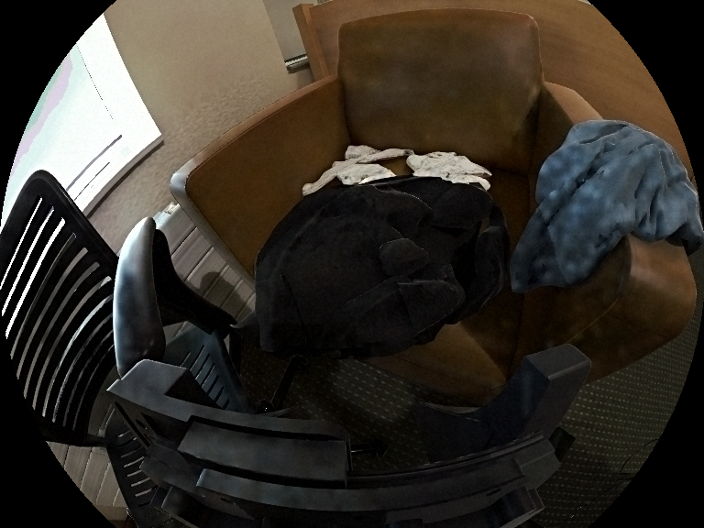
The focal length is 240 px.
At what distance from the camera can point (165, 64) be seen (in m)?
0.35

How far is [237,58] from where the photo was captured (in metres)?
0.52

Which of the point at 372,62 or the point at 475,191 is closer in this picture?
the point at 475,191

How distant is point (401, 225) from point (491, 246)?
105mm

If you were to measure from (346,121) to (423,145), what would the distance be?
25.1cm

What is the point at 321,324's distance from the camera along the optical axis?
0.26 m

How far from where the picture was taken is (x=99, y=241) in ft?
0.57

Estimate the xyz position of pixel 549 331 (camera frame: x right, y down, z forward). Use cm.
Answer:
(21.2, 7.2, 19.5)

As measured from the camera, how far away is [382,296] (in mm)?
228

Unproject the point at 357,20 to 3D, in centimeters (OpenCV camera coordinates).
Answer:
(1.8, -72.1, 46.5)

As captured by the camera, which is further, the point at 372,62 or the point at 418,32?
the point at 372,62

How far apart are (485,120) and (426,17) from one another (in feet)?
1.05

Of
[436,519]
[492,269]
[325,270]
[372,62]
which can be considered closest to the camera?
[436,519]

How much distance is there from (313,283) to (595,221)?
263 mm

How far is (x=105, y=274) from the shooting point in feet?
0.66

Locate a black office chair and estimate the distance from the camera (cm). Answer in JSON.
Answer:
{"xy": [149, 286], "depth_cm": 13.9}

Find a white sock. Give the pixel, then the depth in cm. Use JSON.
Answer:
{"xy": [438, 156], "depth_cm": 54.4}

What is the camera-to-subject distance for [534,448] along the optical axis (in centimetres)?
2.7

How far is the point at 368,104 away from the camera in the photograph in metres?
0.59
